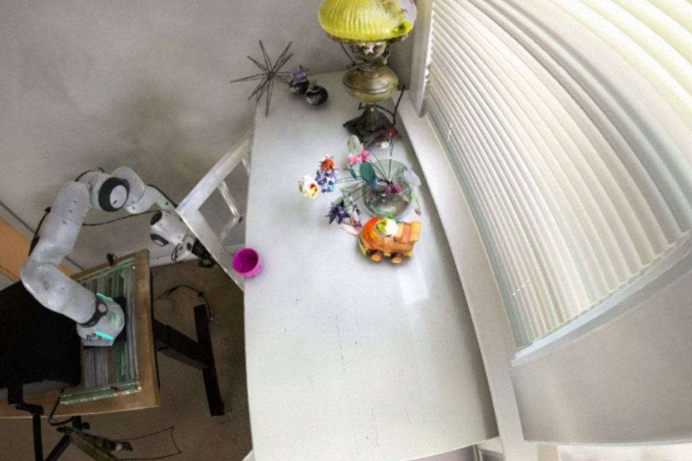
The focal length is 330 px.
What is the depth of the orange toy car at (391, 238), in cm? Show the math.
Physical size ≈ 11.2 cm
Opposite edges: (359, 234), (415, 241)
Apparent size = √((415 - 359)² + (241 - 234)²) = 56 px
Distance from the camera = focal length × physical size / apparent size = 330 × 11.2 / 56 = 66.0 cm
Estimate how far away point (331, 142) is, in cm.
83.4
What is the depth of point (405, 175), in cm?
64.5
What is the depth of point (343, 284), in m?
0.638
